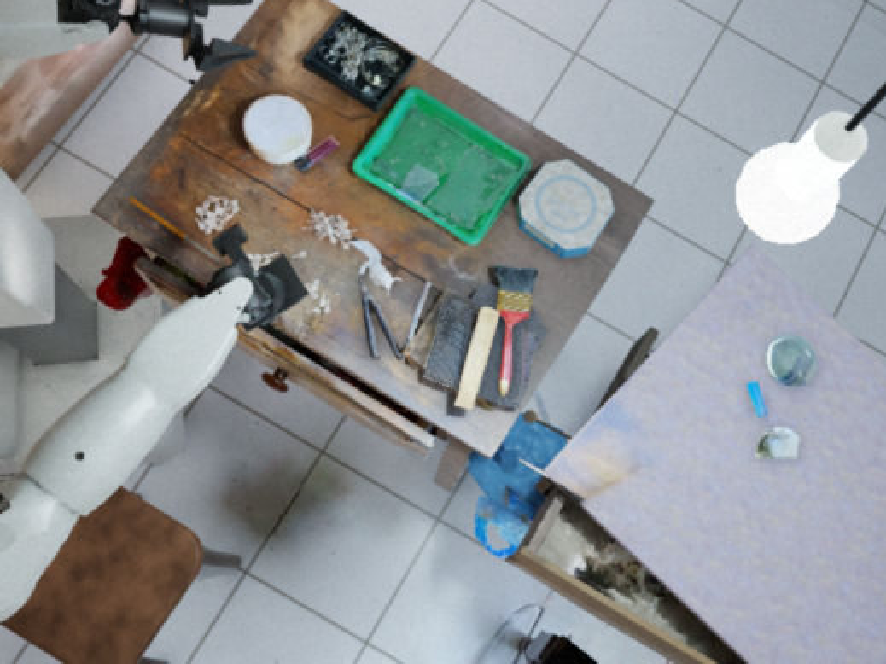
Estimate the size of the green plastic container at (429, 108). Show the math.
True size ≈ 23.7 cm
Edges: (379, 126), (505, 205)
Size in pixels = √((505 - 379)² + (205 - 126)²) = 149 px
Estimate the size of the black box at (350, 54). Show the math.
True size ≈ 15.1 cm
Edges: (321, 35), (397, 86)
Size in pixels = √((397 - 321)² + (86 - 35)²) = 92 px
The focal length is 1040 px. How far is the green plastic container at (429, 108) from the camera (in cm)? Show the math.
Depth = focal length · true size / size in pixels = 1040 · 23.7 / 149 = 165.4 cm
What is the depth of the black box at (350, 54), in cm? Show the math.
Depth = focal length · true size / size in pixels = 1040 · 15.1 / 92 = 170.7 cm
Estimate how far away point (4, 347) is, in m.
1.98
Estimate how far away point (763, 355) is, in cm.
167.6
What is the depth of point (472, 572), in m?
2.31
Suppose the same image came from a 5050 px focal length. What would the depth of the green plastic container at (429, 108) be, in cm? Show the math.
Depth = focal length · true size / size in pixels = 5050 · 23.7 / 149 = 803.3 cm
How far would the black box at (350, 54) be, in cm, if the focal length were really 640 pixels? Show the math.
Depth = focal length · true size / size in pixels = 640 · 15.1 / 92 = 105.0 cm
